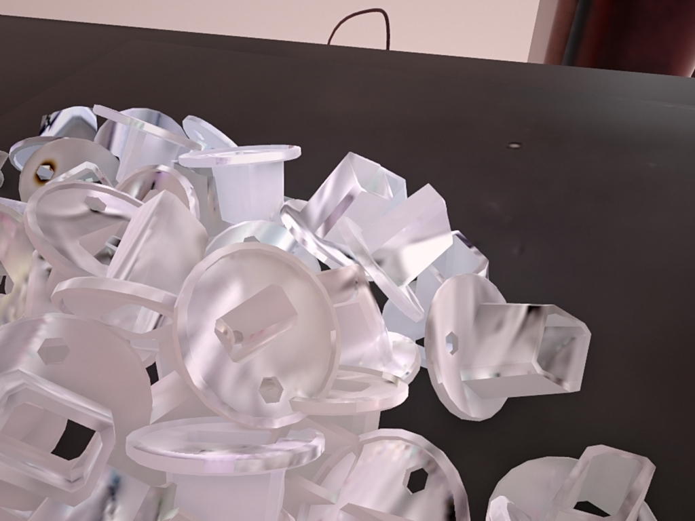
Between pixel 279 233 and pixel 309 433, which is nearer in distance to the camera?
pixel 309 433

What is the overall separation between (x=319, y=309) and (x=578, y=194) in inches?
5.07

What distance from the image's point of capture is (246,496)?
10.3 cm

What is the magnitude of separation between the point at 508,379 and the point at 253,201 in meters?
0.082

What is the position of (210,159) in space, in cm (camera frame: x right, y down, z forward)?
(-3.5, -2.6, 15.8)

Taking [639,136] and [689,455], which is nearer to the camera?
[689,455]

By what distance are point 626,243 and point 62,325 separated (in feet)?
0.523

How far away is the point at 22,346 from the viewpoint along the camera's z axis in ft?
0.343

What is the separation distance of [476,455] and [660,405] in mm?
46

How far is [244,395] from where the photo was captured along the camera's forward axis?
4.11 inches

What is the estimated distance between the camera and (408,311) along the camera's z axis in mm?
149

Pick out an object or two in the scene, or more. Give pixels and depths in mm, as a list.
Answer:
- white plastic cap (395, 248): 149 mm

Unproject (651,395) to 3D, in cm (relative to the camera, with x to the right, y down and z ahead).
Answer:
(7.2, 3.2, 14.7)

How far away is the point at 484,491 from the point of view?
131 millimetres

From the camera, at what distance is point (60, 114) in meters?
0.223

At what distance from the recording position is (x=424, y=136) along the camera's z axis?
249 mm

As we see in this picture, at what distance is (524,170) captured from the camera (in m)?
0.225

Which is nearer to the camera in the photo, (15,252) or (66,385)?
(66,385)
